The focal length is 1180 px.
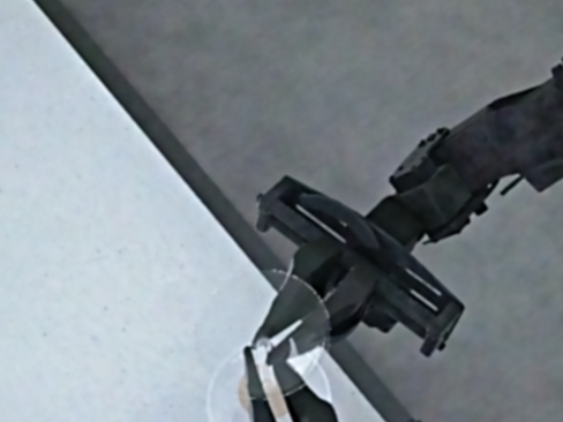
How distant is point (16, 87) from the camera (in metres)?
1.041

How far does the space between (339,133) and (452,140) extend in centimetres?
127.9

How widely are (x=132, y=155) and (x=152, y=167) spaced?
0.022 meters

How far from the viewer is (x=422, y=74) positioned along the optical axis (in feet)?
7.065

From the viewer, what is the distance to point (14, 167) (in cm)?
100.5

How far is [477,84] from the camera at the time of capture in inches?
84.51

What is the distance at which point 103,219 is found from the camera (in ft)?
3.231

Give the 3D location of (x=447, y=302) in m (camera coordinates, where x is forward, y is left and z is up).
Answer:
(0.748, -0.106, -0.059)

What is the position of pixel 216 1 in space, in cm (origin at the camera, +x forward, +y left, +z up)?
(221.3, 12.1, 38.9)

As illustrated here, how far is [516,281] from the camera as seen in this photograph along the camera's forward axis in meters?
1.969

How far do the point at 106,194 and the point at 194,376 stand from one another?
0.178 metres

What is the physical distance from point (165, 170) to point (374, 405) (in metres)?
0.956

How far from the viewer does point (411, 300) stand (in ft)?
2.427

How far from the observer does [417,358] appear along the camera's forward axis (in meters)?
1.903

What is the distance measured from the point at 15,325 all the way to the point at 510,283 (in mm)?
1189

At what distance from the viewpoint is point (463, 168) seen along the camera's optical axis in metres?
0.821

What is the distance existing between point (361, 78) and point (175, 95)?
13.26 inches

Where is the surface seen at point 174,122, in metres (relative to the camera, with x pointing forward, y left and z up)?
(2.092, 0.187, 0.155)
